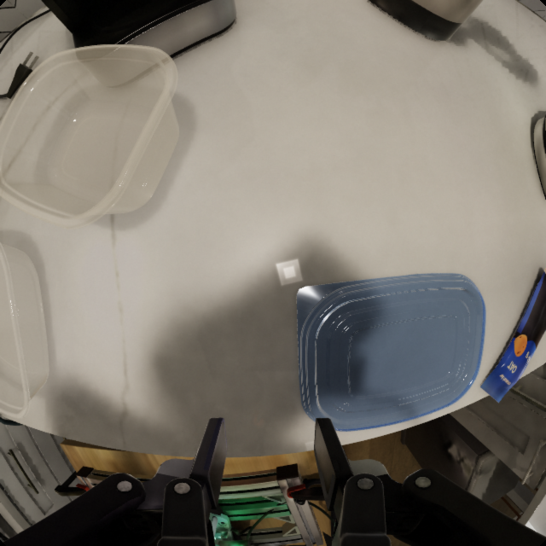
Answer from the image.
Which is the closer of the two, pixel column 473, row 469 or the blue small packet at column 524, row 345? I'd say the blue small packet at column 524, row 345.
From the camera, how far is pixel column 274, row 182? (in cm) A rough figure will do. 16 cm or so.
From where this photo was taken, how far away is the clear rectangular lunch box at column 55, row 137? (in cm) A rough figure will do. It's 15 cm away.
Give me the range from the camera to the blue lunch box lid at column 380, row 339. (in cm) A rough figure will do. Approximately 17 cm.
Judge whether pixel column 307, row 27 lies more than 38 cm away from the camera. No
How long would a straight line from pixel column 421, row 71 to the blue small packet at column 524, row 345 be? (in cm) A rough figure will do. Best guess: 27 cm.
